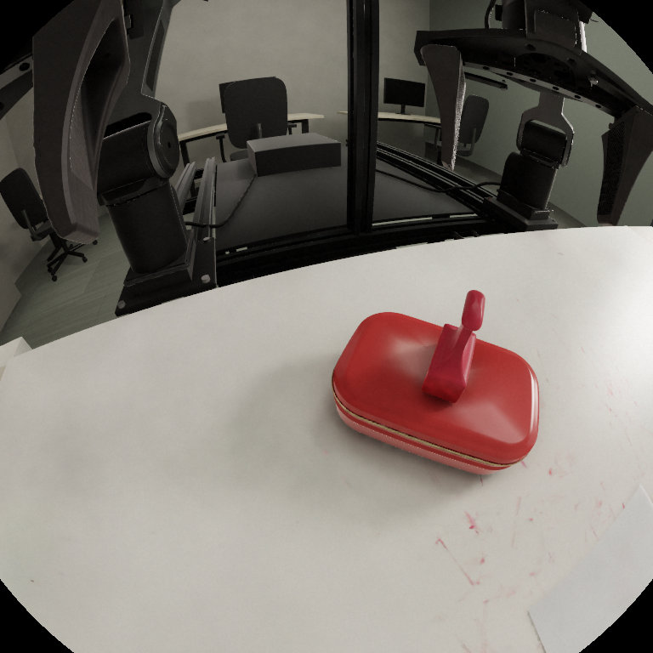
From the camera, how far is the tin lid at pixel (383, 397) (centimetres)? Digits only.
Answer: 14.6
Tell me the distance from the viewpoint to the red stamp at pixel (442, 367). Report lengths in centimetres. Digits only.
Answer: 13.4
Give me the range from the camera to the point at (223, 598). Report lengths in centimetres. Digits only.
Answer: 9.6
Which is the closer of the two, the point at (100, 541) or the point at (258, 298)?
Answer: point at (100, 541)
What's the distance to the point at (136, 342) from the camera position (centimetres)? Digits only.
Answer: 22.6
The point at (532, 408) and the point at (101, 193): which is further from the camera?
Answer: point at (101, 193)
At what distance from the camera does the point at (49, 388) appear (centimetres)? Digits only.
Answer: 18.4
